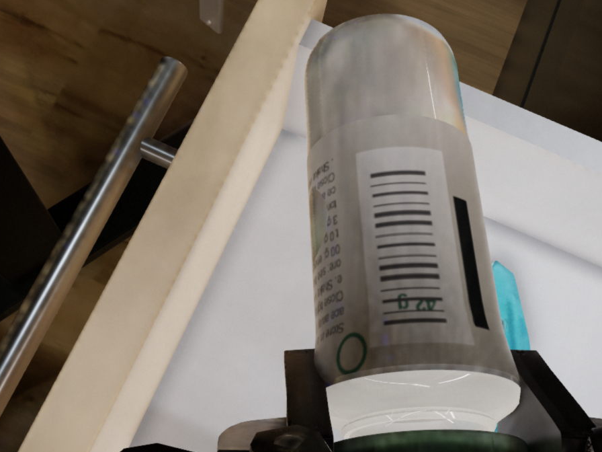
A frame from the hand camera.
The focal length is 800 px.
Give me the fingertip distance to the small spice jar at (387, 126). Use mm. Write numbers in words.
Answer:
fifty-five millimetres
